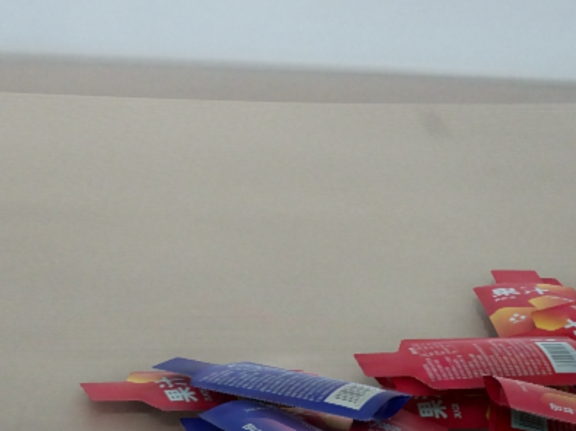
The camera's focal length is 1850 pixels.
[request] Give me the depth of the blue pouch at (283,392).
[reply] 95.3 cm
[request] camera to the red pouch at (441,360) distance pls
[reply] 102.6 cm
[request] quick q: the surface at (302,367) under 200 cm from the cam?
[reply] yes
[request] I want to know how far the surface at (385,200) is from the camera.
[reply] 135.1 cm
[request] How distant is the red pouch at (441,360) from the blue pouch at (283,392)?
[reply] 11.4 cm
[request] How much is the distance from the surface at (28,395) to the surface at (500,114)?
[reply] 71.5 cm
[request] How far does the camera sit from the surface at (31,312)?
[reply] 108.0 cm
